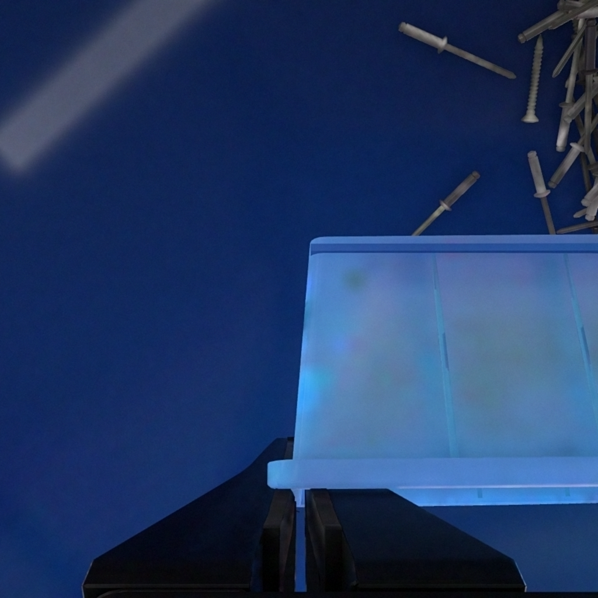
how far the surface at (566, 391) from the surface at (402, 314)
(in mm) ~33 millimetres
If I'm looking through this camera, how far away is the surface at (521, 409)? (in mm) ~116 millimetres
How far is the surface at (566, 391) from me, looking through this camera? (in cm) ~11.8 centimetres
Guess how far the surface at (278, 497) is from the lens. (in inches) ~4.1 inches
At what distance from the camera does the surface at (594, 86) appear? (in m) ~0.230 metres
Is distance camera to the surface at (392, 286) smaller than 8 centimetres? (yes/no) no
